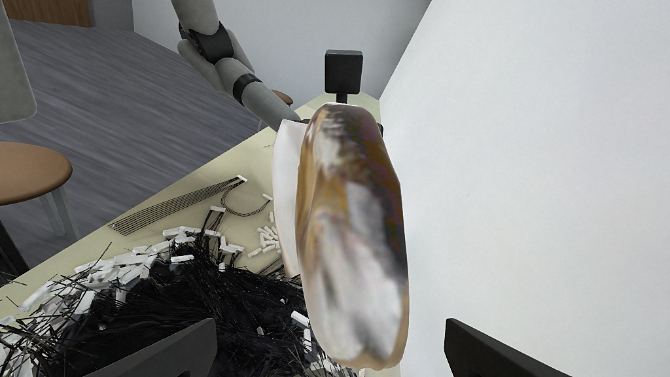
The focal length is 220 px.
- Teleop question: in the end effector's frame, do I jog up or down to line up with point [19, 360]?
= down
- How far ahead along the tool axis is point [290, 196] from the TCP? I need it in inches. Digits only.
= 3.5
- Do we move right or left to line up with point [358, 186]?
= right
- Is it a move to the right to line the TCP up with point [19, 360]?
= no
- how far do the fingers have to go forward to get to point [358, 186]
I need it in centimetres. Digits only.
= 2.5
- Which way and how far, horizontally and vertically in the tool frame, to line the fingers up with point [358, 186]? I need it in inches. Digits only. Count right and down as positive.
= (0.5, -2.0)
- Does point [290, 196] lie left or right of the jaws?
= left
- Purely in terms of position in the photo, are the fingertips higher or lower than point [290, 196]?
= lower
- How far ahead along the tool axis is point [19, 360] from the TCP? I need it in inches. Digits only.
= 3.2
